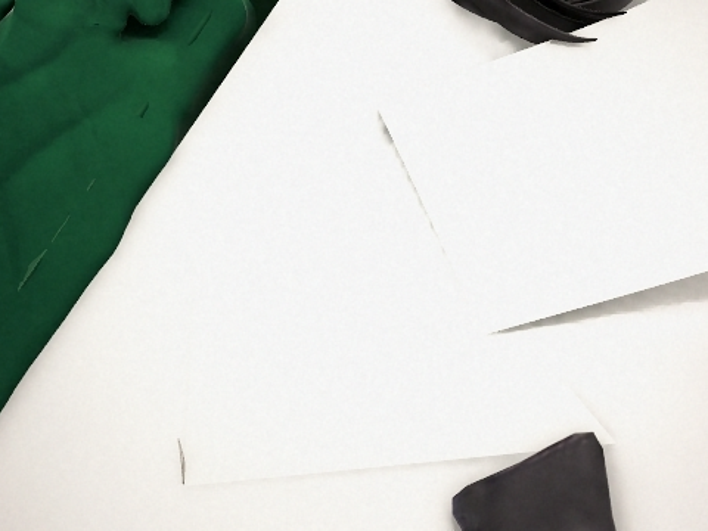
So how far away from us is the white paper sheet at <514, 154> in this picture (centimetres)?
72.3 cm
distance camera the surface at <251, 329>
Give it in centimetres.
66.7 cm
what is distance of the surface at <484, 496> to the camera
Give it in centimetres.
59.6 cm
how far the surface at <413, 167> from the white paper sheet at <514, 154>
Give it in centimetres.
7.0 cm
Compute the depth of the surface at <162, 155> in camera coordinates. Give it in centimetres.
73.0 cm
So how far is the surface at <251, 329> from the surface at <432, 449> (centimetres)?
13.8 cm
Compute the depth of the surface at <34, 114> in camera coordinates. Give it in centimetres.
69.9 cm
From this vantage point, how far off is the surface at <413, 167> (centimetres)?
72.7 cm
